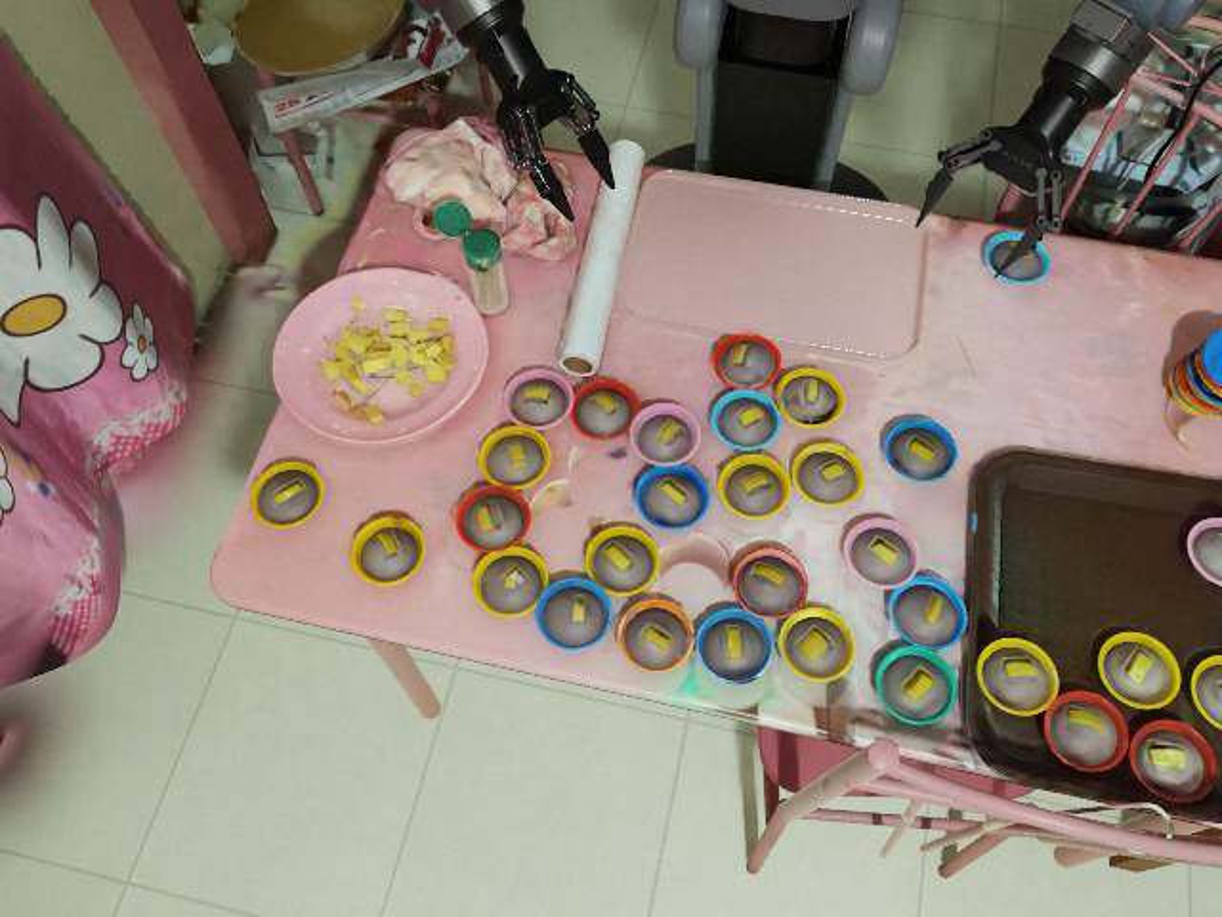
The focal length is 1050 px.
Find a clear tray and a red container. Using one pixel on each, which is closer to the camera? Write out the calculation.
Clear tray: at (778, 266), depth ≈ 127.7 cm
Red container: at (489, 532), depth ≈ 108.9 cm
Compare the depths: 108.9 < 127.7
Answer: red container
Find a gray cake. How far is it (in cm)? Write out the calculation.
Position in the image: (747, 365)
Edge pixels: (717, 363), (774, 363)
Span in pixels = 774 − 717 = 57 px
True span ≈ 6.3 cm
Depth = focal length × true span ÷ span in pixels = 1050 × 6.3 ÷ 57 = 116.1 cm
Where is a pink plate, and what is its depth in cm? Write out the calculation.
Position in the image: (432, 295)
Edge pixels: (273, 357), (488, 357)
Span in pixels = 488 − 273 = 215 px
True span ≈ 24.5 cm
Depth = focal length × true span ÷ span in pixels = 1050 × 24.5 ÷ 215 = 119.7 cm
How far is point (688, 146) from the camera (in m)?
2.034
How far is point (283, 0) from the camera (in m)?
1.959
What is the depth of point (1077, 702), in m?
1.008
